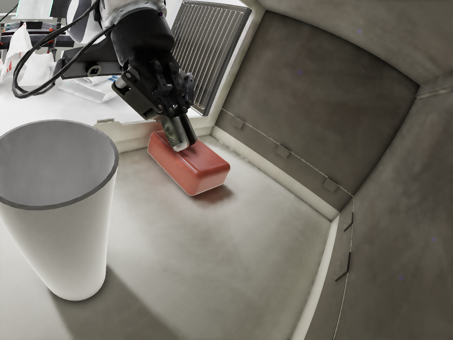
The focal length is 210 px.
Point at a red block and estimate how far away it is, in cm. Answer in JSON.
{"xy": [180, 166], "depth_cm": 23.2}
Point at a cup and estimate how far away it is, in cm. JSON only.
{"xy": [56, 241], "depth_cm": 5.9}
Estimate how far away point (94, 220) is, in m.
0.072
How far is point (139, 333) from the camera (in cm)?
10.2
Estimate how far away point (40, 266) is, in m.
0.065
